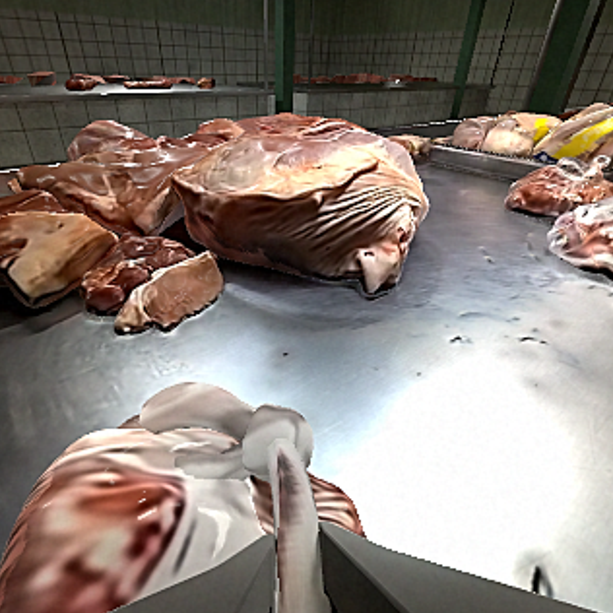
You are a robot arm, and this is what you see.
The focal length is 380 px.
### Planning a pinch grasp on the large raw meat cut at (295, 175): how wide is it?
around 0.257 m

